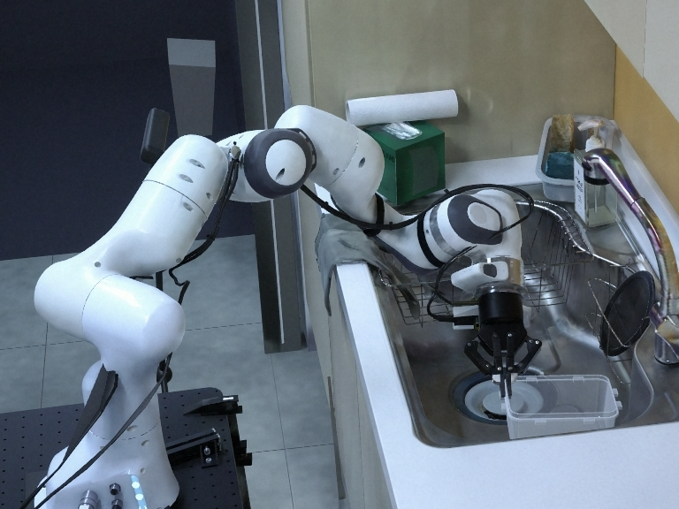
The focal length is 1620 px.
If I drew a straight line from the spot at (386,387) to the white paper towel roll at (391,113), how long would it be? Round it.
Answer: roughly 0.7 m
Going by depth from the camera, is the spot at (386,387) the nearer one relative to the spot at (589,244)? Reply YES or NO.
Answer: YES
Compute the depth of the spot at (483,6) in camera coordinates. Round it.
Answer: roughly 3.1 m
